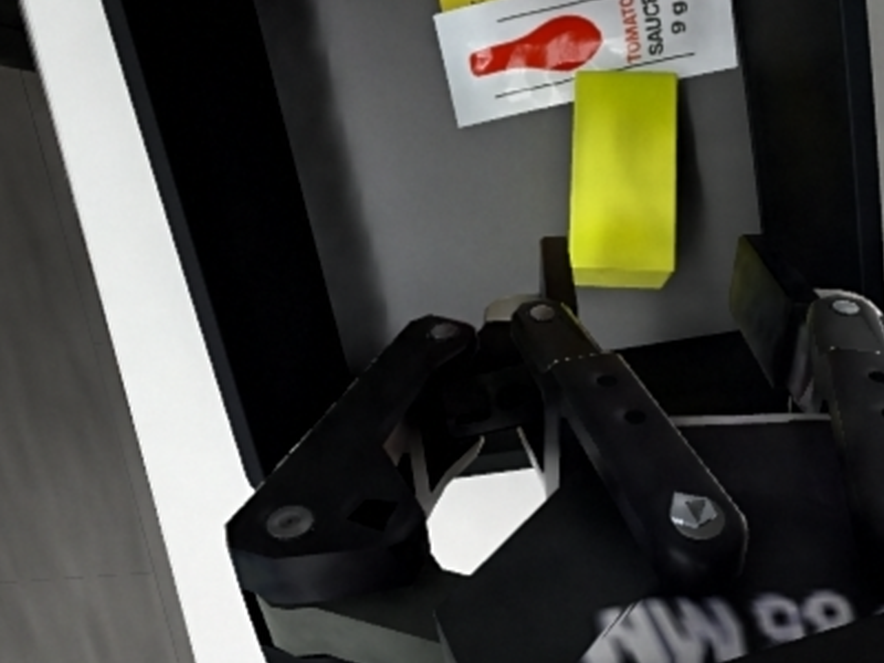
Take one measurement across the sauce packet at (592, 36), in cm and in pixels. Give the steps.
Physical span ≈ 8.4 cm
Opposite edges: (446, 69), (731, 6)
Apparent span = √((731 − 446)² + (69 − 6)²) = 292 px
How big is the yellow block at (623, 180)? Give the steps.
Physical span ≈ 6.3 cm
Opposite edges: (622, 287), (625, 71)
Apparent span = √((625 − 622)² + (287 − 71)²) = 216 px
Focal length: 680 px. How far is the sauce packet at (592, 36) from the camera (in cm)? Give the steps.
Distance from the camera = focal length × physical span ÷ apparent span = 680 × 8.4 ÷ 292 = 19.6 cm
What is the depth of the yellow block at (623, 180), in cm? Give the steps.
Distance from the camera = focal length × physical span ÷ apparent span = 680 × 6.3 ÷ 216 = 19.8 cm
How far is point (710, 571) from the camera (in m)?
0.07
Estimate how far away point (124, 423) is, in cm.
119.7
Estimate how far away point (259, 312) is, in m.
0.19
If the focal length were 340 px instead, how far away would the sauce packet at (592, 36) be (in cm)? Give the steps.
Distance from the camera = focal length × physical span ÷ apparent span = 340 × 8.4 ÷ 292 = 9.8 cm
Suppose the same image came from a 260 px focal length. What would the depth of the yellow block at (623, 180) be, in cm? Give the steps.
Distance from the camera = focal length × physical span ÷ apparent span = 260 × 6.3 ÷ 216 = 7.6 cm
